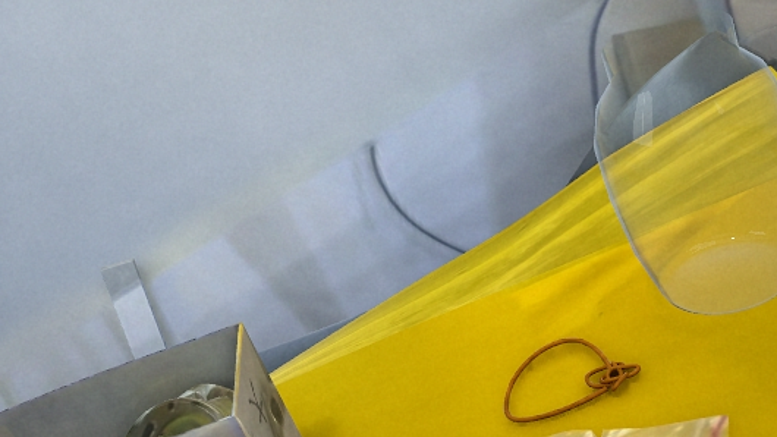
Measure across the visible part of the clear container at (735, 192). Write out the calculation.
Physical size ≈ 18.9 cm
Opposite edges: (663, 14), (738, 312)
Apparent size = √((738 − 663)² + (312 − 14)²) = 307 px
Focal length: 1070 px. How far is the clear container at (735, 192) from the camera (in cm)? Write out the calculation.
Distance = focal length × physical size / apparent size = 1070 × 18.9 / 307 = 65.9 cm
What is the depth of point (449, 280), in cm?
93.4
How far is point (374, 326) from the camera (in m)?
0.882
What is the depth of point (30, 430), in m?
0.646
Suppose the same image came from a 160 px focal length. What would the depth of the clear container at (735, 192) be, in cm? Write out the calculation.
Distance = focal length × physical size / apparent size = 160 × 18.9 / 307 = 9.9 cm
